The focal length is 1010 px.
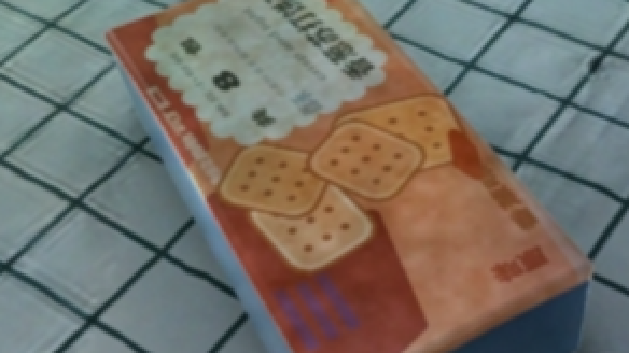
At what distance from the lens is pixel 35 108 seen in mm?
460

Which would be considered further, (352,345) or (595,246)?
(595,246)

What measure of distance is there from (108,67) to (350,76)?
0.149 meters

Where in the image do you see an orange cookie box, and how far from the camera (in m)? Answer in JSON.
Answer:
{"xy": [294, 130], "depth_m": 0.357}

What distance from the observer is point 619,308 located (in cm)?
35.4

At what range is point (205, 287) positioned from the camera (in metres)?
0.381

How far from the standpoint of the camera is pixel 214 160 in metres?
0.351

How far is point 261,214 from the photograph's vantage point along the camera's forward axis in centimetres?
33.1

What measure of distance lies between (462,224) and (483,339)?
39mm

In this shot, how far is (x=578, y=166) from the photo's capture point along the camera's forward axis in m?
0.400

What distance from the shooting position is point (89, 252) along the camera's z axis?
1.309 feet

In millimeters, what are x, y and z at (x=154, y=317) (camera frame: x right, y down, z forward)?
(-59, 52, 374)

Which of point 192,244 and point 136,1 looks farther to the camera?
point 136,1

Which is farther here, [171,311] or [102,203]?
[102,203]

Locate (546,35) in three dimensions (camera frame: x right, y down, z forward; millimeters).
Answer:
(105, -64, 457)

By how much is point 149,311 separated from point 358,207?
3.85 inches

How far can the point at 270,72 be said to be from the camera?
0.379 metres

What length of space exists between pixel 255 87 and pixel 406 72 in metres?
0.056
